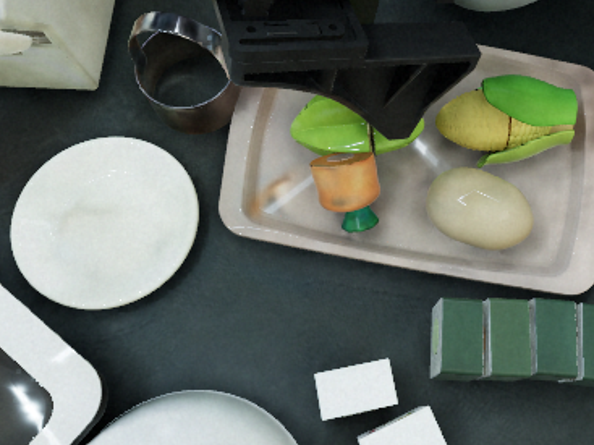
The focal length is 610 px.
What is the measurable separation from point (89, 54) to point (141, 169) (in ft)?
0.241

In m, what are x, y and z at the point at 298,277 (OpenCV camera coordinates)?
(0.002, 0.031, 0.346)

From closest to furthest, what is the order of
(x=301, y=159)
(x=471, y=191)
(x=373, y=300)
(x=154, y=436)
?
(x=154, y=436) < (x=471, y=191) < (x=373, y=300) < (x=301, y=159)

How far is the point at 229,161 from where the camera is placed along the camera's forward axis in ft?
1.172

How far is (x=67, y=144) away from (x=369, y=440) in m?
0.244

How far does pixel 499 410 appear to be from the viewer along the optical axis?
0.317 m

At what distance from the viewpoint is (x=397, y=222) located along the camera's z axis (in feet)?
1.145

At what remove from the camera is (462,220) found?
31.0cm

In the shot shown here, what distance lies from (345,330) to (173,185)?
0.128m

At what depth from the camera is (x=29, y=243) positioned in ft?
1.162

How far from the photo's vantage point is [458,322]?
29.5 centimetres

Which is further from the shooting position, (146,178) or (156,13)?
(146,178)

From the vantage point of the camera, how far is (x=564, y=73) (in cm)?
36.1

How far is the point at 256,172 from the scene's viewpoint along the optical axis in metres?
0.363

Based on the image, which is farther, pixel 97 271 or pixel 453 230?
pixel 97 271

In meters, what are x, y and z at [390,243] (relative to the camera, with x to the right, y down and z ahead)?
(0.054, 0.012, 0.346)

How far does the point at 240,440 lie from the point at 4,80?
0.255 m
